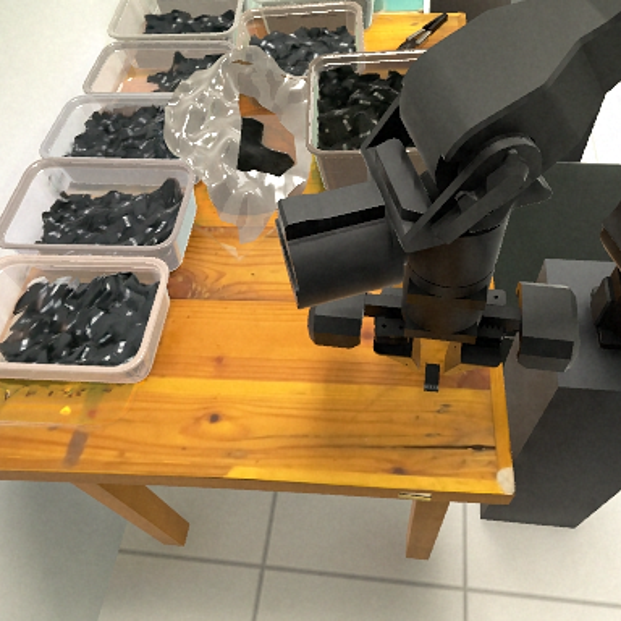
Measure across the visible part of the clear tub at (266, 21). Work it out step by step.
Physical size: about 16.2 cm
Edges: (237, 26), (363, 26)
Apparent size = 363 - 237 = 126 px
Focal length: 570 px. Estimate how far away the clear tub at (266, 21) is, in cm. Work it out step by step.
Depth = focal length * physical size / apparent size = 570 * 16.2 / 126 = 73.3 cm
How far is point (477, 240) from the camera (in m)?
0.306
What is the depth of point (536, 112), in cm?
24.0
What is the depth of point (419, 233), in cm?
27.3
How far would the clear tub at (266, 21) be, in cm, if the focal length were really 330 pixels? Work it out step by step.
Depth = focal length * physical size / apparent size = 330 * 16.2 / 126 = 42.4 cm
